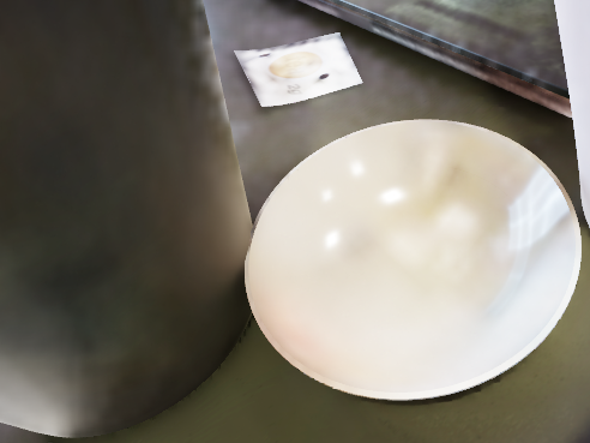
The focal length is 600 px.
Give me the width of the beige bowl seen at (330, 277), please. Give it in mm. Answer in JSON.
Answer:
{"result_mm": 168}
What's the straight distance from the beige bowl seen at (330, 277) over to the small white packet seen at (286, 64), in mm? Answer in JSON.
Answer:
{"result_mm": 227}
Next: the small white packet seen at (286, 64) or the beige bowl seen at (330, 277), which is closer to the camera? Answer in JSON.
Answer:
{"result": "beige bowl"}
